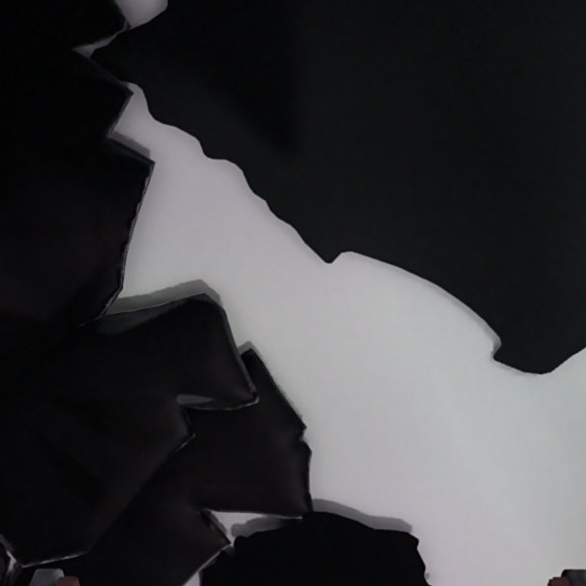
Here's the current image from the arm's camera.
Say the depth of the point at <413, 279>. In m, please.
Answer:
0.222m.
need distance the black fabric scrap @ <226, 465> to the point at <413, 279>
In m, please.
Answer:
0.099m.
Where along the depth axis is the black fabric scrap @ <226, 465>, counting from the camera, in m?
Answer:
0.232m.
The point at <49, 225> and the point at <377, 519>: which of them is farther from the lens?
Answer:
The point at <377, 519>.
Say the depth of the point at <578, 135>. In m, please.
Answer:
0.198m.
